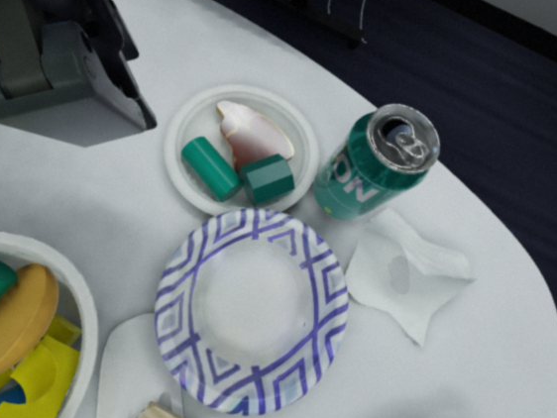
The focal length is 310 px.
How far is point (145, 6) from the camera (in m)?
0.368
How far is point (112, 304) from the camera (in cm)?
25.4
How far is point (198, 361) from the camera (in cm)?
22.9
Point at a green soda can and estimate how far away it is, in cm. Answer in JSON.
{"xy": [356, 172], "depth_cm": 22.3}
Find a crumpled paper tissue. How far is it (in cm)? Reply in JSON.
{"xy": [395, 239], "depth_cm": 28.2}
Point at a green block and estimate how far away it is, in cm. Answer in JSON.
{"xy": [275, 176], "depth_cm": 27.4}
